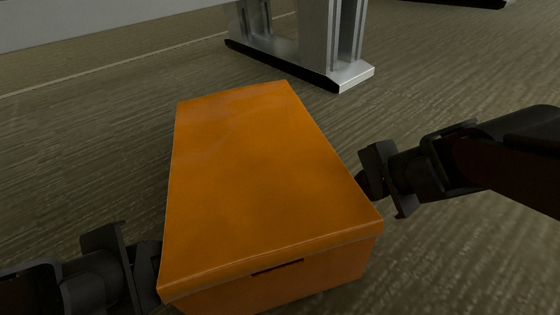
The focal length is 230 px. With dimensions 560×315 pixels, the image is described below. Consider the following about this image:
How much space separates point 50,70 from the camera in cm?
124.4

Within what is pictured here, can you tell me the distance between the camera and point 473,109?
679 mm

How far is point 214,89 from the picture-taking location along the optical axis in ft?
2.990

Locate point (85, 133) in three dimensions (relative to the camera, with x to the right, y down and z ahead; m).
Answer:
(-0.628, -0.077, 0.759)

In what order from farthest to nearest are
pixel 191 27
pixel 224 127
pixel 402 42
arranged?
pixel 191 27
pixel 402 42
pixel 224 127

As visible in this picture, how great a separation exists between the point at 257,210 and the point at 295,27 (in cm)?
145.4

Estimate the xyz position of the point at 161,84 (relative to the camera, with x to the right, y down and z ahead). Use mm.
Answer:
(-499, -308, 991)

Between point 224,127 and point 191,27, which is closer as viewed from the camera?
point 224,127

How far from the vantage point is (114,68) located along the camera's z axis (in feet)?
3.892

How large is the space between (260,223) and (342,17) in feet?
2.571

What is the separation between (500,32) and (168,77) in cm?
154.6

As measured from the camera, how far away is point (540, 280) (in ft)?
1.159

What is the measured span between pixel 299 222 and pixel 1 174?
2.841 ft

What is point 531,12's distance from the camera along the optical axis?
4.193ft

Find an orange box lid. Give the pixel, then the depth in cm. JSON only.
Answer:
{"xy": [259, 155], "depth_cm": 36.6}

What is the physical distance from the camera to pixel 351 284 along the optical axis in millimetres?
370

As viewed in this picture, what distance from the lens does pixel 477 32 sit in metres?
1.125
